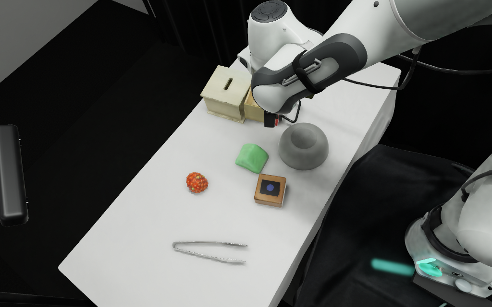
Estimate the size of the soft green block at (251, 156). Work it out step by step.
Real size: about 9.4 cm
Opposite edges: (240, 151), (265, 164)
Size in the image = sqrt((265 - 240)^2 + (164 - 151)^2) = 28 px
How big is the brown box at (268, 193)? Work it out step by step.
Real size: about 9.3 cm
Opposite edges: (267, 205), (272, 175)
Size in the image = sqrt((272 - 267)^2 + (205 - 175)^2) = 30 px
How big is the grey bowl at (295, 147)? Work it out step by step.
Real size: about 16.6 cm
Opposite edges: (277, 146), (329, 146)
Size in the image = 329 - 277 = 52 px
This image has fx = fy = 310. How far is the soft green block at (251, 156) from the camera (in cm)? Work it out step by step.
Depth = focal length * real size / size in the image = 310 * 9.4 / 28 = 104.1 cm
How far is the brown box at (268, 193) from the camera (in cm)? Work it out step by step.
Depth = focal length * real size / size in the image = 310 * 9.3 / 30 = 96.1 cm
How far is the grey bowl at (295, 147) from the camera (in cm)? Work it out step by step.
Depth = focal length * real size / size in the image = 310 * 16.6 / 52 = 99.0 cm
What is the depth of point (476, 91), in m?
1.27
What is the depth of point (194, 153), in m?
1.08
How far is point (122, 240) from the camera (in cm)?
96.8
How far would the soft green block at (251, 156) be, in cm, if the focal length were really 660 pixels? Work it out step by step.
Depth = focal length * real size / size in the image = 660 * 9.4 / 28 = 221.6 cm
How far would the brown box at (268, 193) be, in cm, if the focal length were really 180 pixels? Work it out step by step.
Depth = focal length * real size / size in the image = 180 * 9.3 / 30 = 55.8 cm
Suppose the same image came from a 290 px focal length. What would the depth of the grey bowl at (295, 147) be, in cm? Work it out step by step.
Depth = focal length * real size / size in the image = 290 * 16.6 / 52 = 92.6 cm
